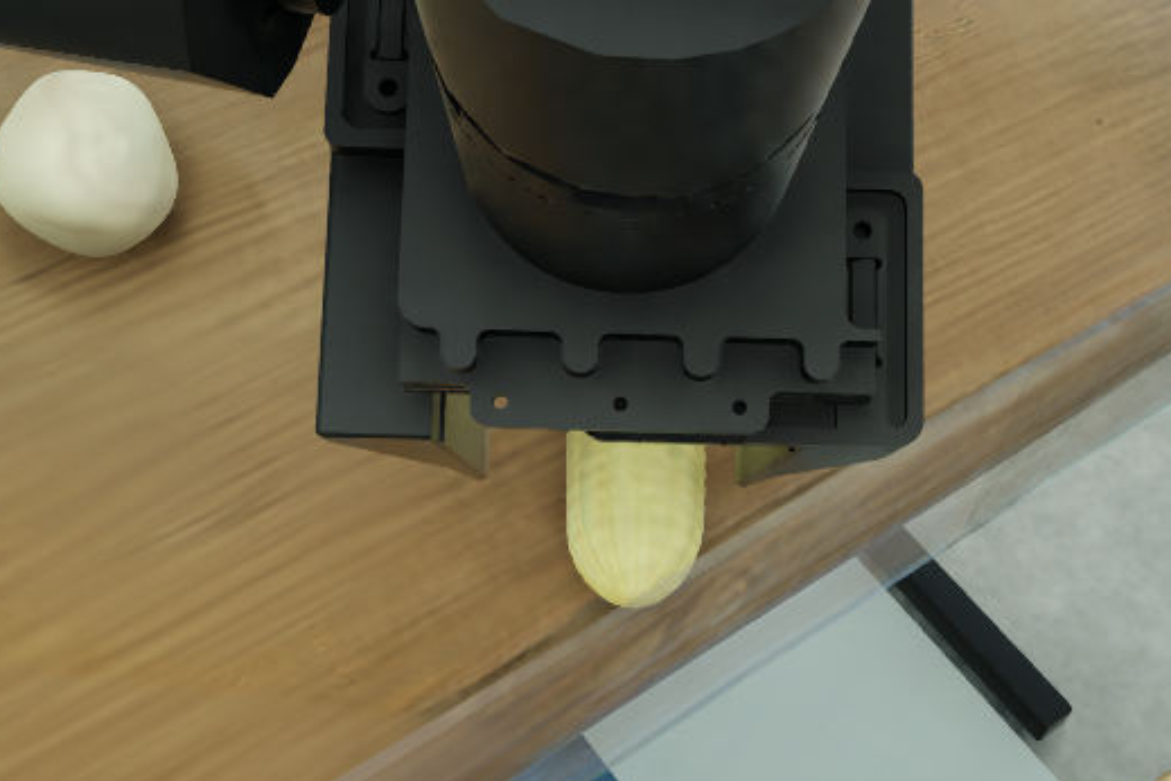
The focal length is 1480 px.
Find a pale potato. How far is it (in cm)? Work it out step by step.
Position in the image: (66, 161)
Endpoints: (20, 98), (153, 231)
Apparent span = √((153 − 20)² + (231 − 98)²) = 188 px
Real span ≈ 4.8 cm
Depth = focal length × real span / apparent span = 1480 × 4.8 / 188 = 37.8 cm
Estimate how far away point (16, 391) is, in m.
0.36
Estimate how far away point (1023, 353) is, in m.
0.39
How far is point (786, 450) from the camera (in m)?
0.28
